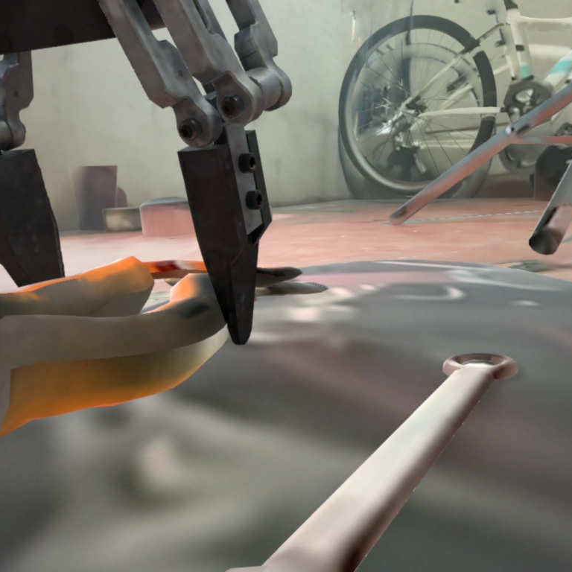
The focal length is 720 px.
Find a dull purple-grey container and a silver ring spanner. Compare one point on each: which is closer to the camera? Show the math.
Dull purple-grey container: at (92, 194), depth ≈ 168.1 cm
Silver ring spanner: at (330, 545), depth ≈ 12.0 cm
Compare the depths: 12.0 < 168.1
Closer: silver ring spanner
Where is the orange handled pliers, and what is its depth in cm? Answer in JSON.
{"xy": [87, 347], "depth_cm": 15.6}
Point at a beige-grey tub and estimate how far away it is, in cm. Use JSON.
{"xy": [126, 215], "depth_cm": 163.8}
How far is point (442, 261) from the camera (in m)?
0.55
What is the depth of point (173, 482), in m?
0.18
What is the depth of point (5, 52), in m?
0.18
